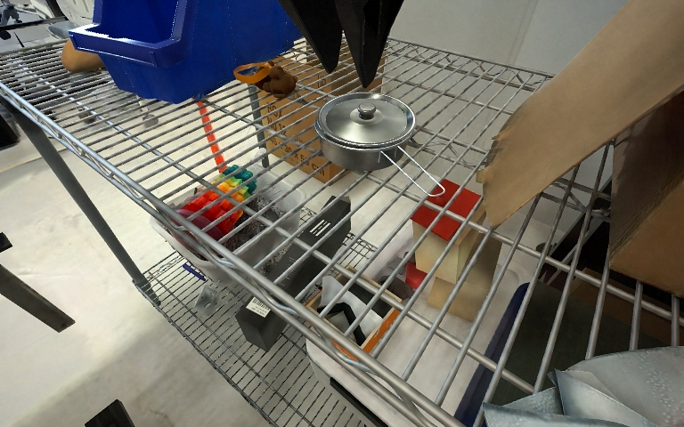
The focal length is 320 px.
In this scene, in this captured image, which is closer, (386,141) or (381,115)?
(386,141)

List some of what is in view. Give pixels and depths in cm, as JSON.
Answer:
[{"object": "silver lid", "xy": [334, 118], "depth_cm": 32.1}]

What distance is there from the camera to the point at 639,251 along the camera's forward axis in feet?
0.69

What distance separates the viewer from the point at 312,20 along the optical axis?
0.819 ft

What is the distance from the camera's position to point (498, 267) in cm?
75.8

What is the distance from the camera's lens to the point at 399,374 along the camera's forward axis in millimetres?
578

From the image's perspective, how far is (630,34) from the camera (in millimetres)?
281

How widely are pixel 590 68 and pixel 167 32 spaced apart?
1.714 feet

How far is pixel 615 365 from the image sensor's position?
17.6 cm

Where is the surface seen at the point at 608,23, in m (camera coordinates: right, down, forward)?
(0.323, -0.230, 0.390)

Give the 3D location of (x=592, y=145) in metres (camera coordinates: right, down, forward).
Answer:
(0.143, -0.039, 0.184)

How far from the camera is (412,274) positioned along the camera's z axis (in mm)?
708

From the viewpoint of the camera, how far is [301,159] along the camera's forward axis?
1.44m

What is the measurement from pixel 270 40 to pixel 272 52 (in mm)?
18

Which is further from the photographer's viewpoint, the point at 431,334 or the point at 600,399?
the point at 431,334

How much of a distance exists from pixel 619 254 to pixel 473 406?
1.340 feet

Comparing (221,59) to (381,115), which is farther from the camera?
(221,59)

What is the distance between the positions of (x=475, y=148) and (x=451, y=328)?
0.43m
